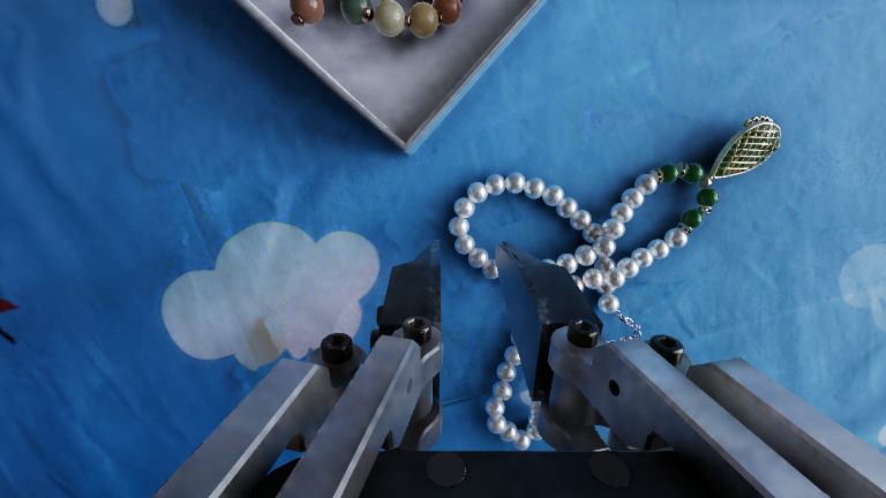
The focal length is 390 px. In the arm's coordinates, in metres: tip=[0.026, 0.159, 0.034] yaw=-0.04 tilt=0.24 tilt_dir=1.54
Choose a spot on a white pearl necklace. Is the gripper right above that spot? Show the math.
White pearl necklace: at (763, 128)
Going straight down, the gripper lands at: (463, 241)
Error right in the image ≈ 0.108 m
Error up in the image ≈ 0.044 m
Image right, in the arm's axes = (cos(yaw), sin(yaw)) = (cos(-0.04), sin(-0.04)) = (0.999, -0.040)
Image up, in the arm's axes = (-sin(yaw), cos(yaw)) = (0.040, 0.999)
Move = error right × image right + error up × image up = 0.108 × (0.999, -0.040) + 0.044 × (0.040, 0.999) = (0.110, 0.040) m
Goal = tip + move = (0.026, 0.159) + (0.110, 0.040) = (0.136, 0.199) m
Length of the move = √(0.110² + 0.040²) = 0.117 m
Lined up (within 0.02 m)? 0.117 ≥ 0.02, so no
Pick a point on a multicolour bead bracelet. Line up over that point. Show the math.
Multicolour bead bracelet: at (418, 15)
Going straight down, the gripper lands at: (463, 241)
Error right in the image ≈ -0.018 m
Error up in the image ≈ 0.076 m
Image right, in the arm's axes = (cos(yaw), sin(yaw)) = (cos(-0.04), sin(-0.04)) = (0.999, -0.040)
Image up, in the arm's axes = (-sin(yaw), cos(yaw)) = (0.040, 0.999)
Move = error right × image right + error up × image up = -0.018 × (0.999, -0.040) + 0.076 × (0.040, 0.999) = (-0.015, 0.077) m
Goal = tip + move = (0.026, 0.159) + (-0.015, 0.077) = (0.011, 0.236) m
Length of the move = √((-0.015)² + 0.077²) = 0.078 m
Lined up to begin with (within 0.02 m)? 0.078 ≥ 0.02, so no
